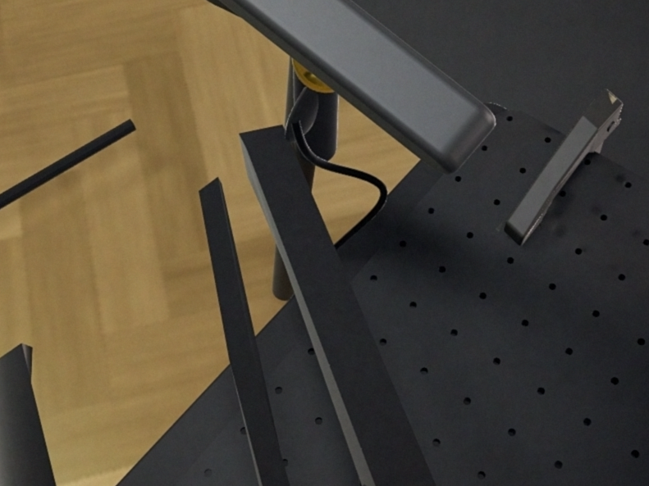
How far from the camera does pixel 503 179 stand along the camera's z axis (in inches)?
24.15

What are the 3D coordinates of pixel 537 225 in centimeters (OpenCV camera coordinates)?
(13.6, -1.1, 59.7)

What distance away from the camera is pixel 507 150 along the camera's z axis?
62.4cm

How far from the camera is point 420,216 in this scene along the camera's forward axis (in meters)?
0.60

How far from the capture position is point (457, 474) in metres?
0.53

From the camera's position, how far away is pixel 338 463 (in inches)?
21.01

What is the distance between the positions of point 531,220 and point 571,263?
0.120 ft

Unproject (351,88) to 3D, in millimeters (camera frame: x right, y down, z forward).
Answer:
(12, -68, 408)

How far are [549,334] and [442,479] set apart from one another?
10.9cm

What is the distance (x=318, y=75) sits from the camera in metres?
0.43

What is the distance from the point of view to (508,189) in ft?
2.00

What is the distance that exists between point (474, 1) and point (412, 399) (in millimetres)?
409

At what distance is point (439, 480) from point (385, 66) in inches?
9.56

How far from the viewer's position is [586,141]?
579mm

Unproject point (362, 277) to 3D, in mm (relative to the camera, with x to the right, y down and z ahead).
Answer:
(24, 21, 586)

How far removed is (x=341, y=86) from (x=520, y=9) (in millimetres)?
446

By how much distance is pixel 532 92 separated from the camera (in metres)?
0.76

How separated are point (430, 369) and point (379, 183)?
117mm
